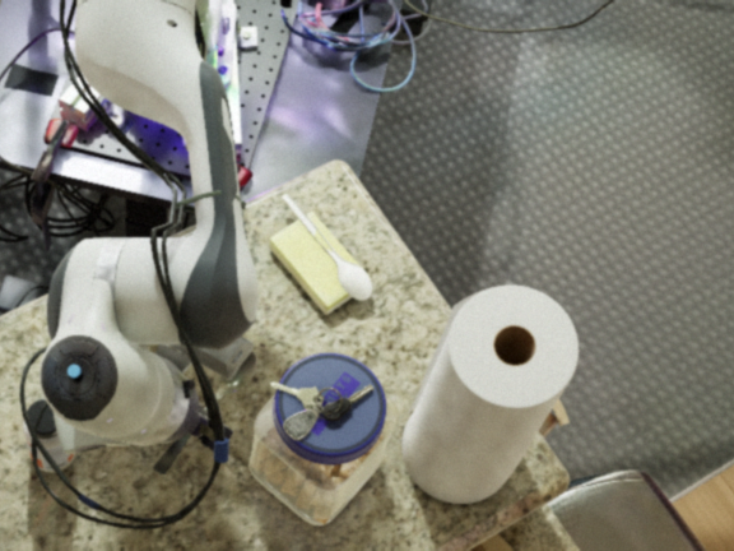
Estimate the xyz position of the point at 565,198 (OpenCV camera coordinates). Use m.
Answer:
(0.425, -0.166, 2.893)

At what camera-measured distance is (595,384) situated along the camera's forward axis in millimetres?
2691

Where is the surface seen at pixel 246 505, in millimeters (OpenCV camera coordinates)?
(-133, 254, 1478)

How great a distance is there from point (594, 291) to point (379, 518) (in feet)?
4.594

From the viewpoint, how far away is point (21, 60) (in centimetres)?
199.4

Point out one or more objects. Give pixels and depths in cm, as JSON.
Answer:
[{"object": "white plastic spoon", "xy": [352, 278], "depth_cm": 159.2}, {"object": "kitchen sponge", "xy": [301, 250], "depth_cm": 161.4}, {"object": "white paper towel roll", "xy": [487, 387], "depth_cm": 127.2}]

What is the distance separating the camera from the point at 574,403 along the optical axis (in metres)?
2.665

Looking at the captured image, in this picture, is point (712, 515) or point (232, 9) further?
point (712, 515)

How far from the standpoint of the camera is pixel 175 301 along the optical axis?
114.2cm

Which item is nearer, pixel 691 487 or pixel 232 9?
pixel 232 9

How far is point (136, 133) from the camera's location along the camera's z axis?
1.945 meters

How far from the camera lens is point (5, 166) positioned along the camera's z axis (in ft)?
6.288

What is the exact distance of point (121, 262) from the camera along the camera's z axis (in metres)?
1.162

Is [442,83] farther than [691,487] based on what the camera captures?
Yes

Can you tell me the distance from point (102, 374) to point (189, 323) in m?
0.089

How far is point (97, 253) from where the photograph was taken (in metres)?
1.173

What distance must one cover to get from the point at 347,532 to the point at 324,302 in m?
0.274

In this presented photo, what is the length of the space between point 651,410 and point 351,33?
1050 mm
